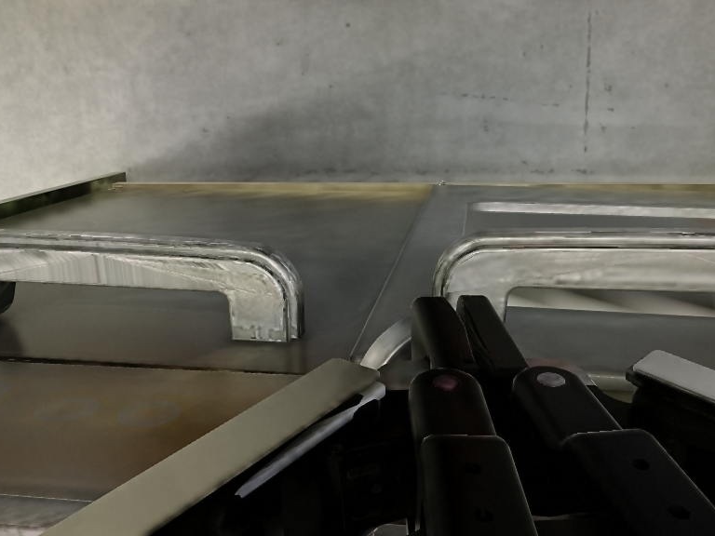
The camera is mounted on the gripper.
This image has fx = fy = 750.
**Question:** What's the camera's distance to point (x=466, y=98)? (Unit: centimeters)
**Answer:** 66.8 centimeters.

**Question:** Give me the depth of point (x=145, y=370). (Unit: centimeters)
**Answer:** 24.9 centimeters.

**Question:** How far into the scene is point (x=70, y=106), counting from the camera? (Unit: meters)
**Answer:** 0.728 meters.

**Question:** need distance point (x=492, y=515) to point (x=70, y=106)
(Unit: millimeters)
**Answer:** 730 millimeters.

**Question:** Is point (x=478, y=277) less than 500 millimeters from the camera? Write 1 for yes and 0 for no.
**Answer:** 1

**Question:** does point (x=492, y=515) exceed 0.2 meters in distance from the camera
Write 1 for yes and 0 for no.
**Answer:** 0

